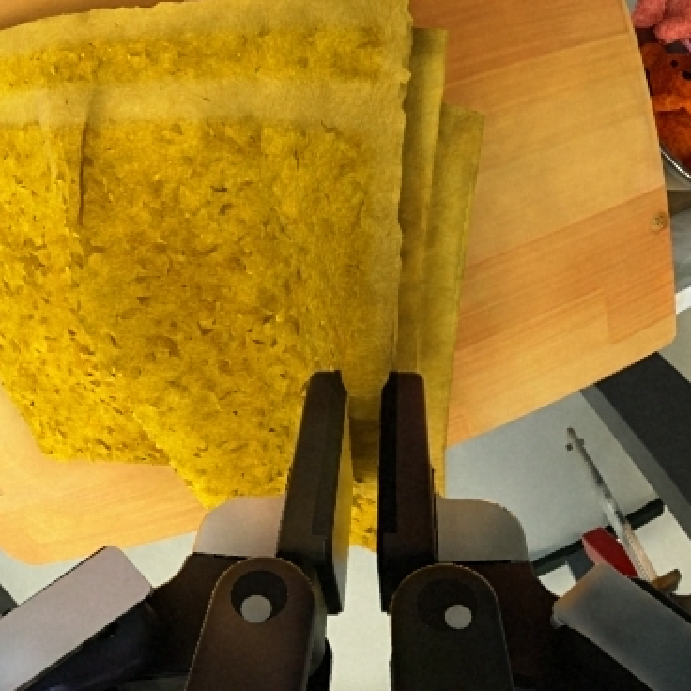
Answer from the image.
Input: how about the surface at [348, 199], is it farther than 3 centimeters from the camera
Answer yes or no.
Output: yes
Input: how about the surface at [494, 556], is it farther than 9.6 centimeters from the camera
Answer yes or no.
Output: no
Input: how about the surface at [596, 517], is it farther than 200 centimeters from the camera
Answer yes or no.
Output: no
Input: how about the surface at [487, 318], is it farther than 8 centimeters from the camera
Answer yes or no.
Output: yes
Input: how about the surface at [250, 122], is it farther than 20 centimeters from the camera
Answer yes or no.
Output: no
Input: how about the surface at [468, 166], is it farther than 4 centimeters from the camera
Answer yes or no.
Output: yes
Input: At what distance from the camera does the surface at [635, 175] appear?
Output: 14.1 centimeters
